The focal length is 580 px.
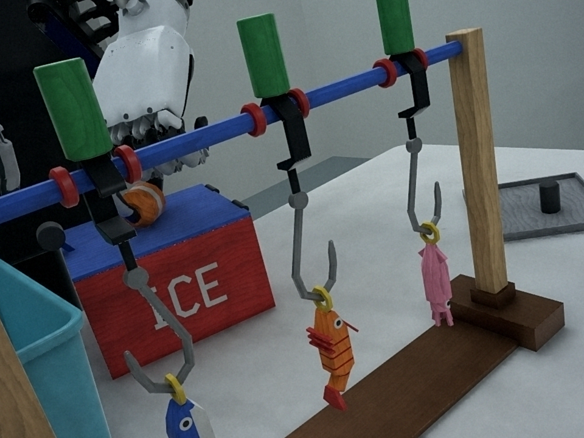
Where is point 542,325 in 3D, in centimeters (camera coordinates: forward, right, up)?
(36.1, 16.0, -6.8)

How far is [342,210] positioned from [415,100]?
1.233 feet

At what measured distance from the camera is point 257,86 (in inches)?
10.10

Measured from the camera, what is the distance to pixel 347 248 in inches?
22.61

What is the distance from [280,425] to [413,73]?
0.223 m

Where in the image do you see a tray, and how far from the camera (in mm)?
[544, 207], 535 mm

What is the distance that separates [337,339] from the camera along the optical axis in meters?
0.304

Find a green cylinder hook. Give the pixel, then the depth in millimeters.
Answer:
(75,90), 205 millimeters

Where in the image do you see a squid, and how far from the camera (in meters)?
(433, 267), 0.345 meters

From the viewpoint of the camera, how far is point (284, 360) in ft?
1.381

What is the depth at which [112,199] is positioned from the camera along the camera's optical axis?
236 millimetres

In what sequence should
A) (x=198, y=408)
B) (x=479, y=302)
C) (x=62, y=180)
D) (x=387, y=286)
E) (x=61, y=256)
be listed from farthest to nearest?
(x=61, y=256) → (x=387, y=286) → (x=479, y=302) → (x=198, y=408) → (x=62, y=180)

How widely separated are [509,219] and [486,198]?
203 mm

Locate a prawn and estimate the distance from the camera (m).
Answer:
(330, 328), 0.299 m

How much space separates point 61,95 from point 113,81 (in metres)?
0.254

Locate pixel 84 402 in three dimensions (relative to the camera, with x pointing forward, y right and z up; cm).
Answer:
(34.2, -12.0, -10.6)

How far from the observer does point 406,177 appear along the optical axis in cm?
73.2

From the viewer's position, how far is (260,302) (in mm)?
490

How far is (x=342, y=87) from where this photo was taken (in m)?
0.281

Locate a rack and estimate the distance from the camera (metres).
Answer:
(384, 412), 0.340 metres

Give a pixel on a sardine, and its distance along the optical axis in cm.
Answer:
(181,412), 25.4 cm

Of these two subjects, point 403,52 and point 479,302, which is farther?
point 479,302
